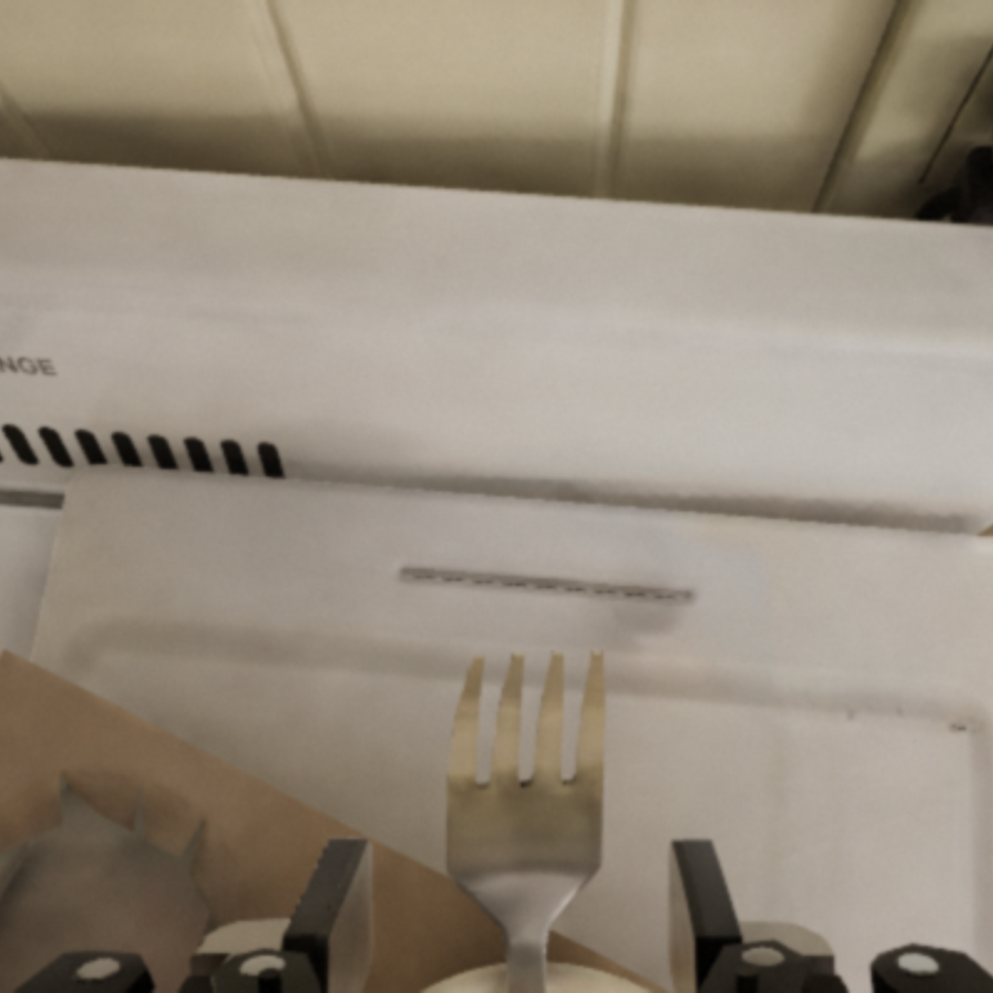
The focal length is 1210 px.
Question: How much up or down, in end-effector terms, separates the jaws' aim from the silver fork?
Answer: 0.8 cm up

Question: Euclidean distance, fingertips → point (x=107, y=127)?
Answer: 24.5 cm

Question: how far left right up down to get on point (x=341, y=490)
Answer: 5.6 cm to the left, 4.8 cm up

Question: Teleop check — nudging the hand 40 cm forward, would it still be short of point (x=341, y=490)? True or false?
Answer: false

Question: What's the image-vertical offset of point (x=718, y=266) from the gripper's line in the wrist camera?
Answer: 11.0 cm up

